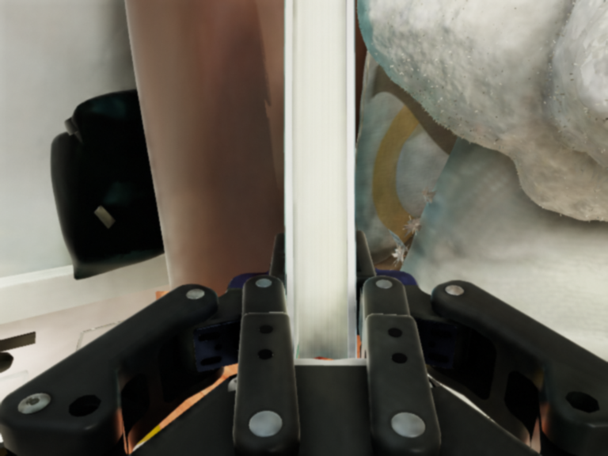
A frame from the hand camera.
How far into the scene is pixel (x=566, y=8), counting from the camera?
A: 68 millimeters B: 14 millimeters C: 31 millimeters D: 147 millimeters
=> D
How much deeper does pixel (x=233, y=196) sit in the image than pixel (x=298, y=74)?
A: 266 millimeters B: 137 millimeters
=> A
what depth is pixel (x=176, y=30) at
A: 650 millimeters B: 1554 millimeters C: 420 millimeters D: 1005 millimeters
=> C
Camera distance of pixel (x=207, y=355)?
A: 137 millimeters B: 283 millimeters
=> A
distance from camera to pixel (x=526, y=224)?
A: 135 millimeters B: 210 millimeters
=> B
